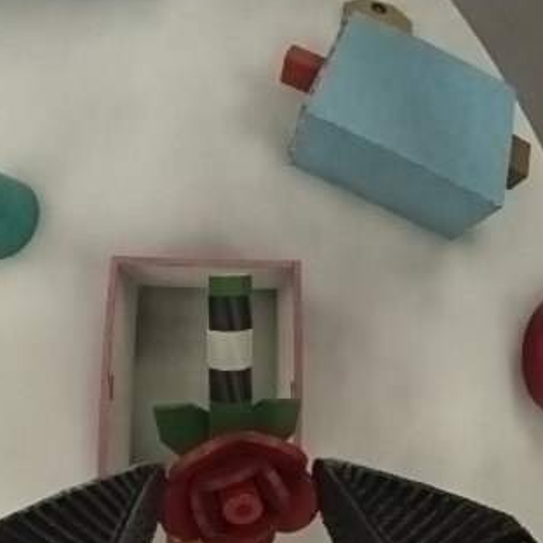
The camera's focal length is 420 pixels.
* **depth to the rose at (242,465):** 93mm.
* **the vase at (13,206) camera distance:** 183mm.
* **the point at (274,67) depth (from camera):** 245mm.
* **nearer to lens (the point at (101,86) / the blue box at (411,96)):** The blue box at (411,96).
* **the point at (460,298) camera distance:** 225mm.
